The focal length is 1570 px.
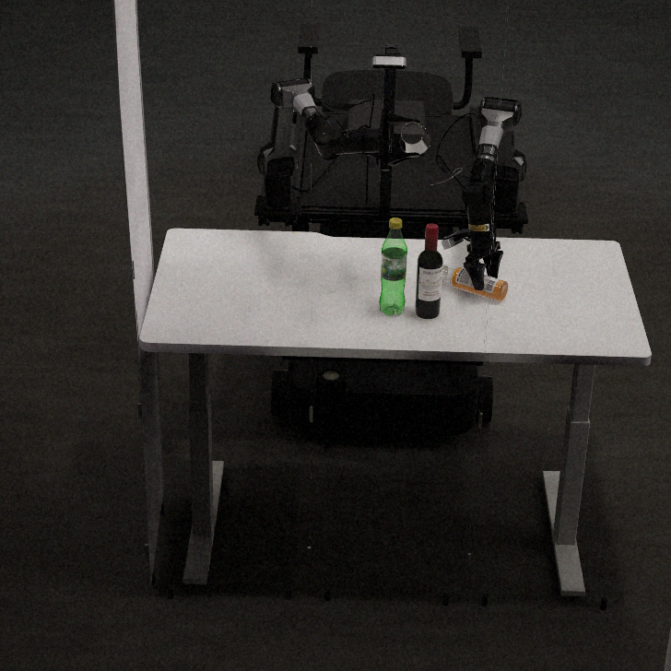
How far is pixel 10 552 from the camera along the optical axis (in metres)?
4.174

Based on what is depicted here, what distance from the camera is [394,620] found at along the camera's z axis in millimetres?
3969

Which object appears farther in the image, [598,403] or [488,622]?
[598,403]

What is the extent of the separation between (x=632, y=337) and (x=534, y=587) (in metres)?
0.770

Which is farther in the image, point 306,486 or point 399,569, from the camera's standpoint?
point 306,486

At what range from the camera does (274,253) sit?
4.064m

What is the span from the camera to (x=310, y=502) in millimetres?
4393

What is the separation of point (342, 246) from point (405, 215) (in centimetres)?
28.4

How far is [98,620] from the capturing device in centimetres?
394.6

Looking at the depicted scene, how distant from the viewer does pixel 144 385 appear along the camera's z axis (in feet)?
12.440

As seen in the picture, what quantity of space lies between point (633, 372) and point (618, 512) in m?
0.762

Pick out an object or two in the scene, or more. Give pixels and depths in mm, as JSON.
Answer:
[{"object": "transparent cup", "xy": [412, 133], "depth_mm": 3628}, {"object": "green soda bottle", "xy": [389, 259], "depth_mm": 3718}, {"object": "dark wine bottle", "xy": [428, 299], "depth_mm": 3754}]

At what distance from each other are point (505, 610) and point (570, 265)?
0.897m

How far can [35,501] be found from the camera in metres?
4.370

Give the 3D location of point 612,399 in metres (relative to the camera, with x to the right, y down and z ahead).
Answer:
(0.861, 0.199, 4.890)

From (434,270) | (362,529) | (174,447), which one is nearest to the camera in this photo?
(434,270)

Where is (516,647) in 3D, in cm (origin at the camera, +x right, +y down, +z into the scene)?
(44.8, 77.3, 389.2)

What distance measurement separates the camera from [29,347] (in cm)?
509.2
